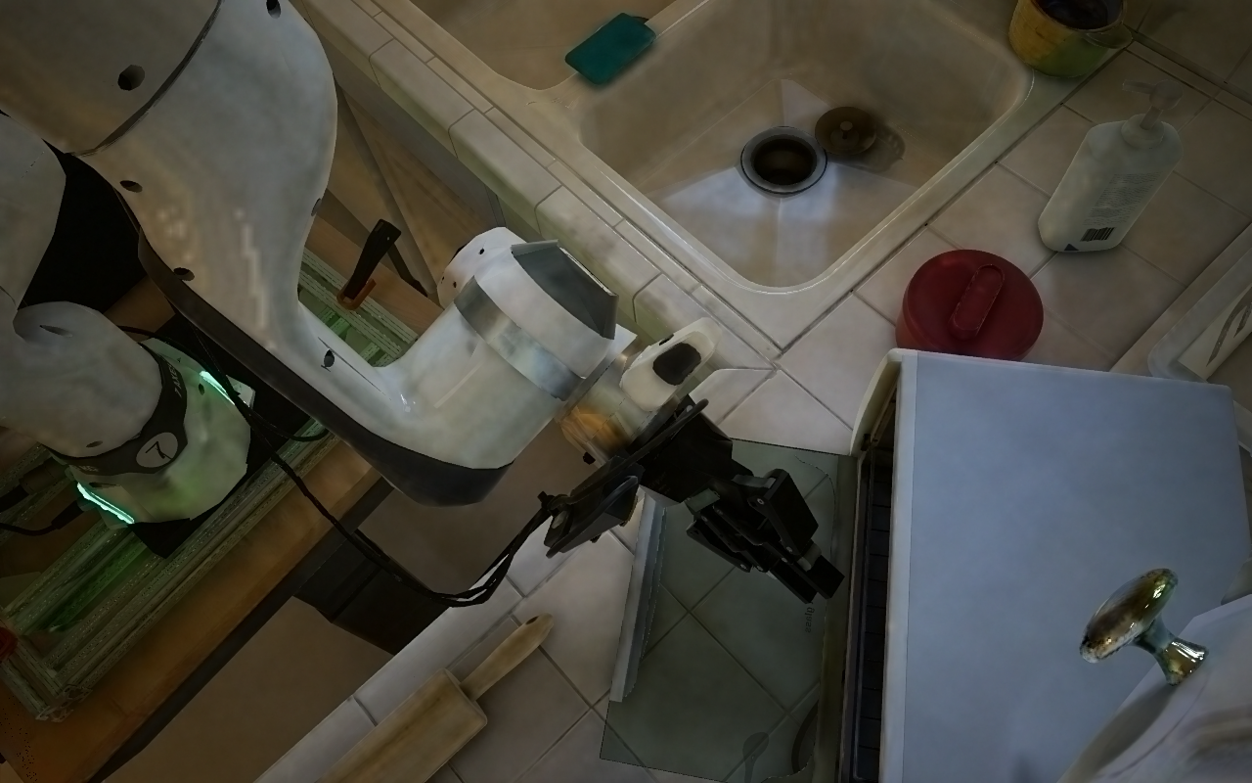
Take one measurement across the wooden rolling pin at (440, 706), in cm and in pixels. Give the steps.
Physical size ≈ 5.7 cm
Endpoints: (420, 685), (470, 739)
Size in pixels = √((470 − 420)² + (739 − 685)²) = 74 px
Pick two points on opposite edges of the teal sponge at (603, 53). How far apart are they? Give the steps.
Physical size ≈ 9.8 cm
Endpoints: (580, 72), (642, 23)
Size in pixels = √((642 − 580)² + (72 − 23)²) = 79 px
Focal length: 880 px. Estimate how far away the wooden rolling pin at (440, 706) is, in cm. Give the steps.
Distance = focal length × physical size ÷ size in pixels = 880 × 5.7 ÷ 74 = 67.8 cm
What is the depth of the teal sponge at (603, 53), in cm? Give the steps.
Distance = focal length × physical size ÷ size in pixels = 880 × 9.8 ÷ 79 = 109.2 cm
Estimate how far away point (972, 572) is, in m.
0.540
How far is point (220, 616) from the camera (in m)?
0.872
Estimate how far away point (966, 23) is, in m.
1.007
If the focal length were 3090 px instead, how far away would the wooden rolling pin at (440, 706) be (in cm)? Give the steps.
Distance = focal length × physical size ÷ size in pixels = 3090 × 5.7 ÷ 74 = 238.0 cm
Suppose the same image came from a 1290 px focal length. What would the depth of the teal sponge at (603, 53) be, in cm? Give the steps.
Distance = focal length × physical size ÷ size in pixels = 1290 × 9.8 ÷ 79 = 160.0 cm
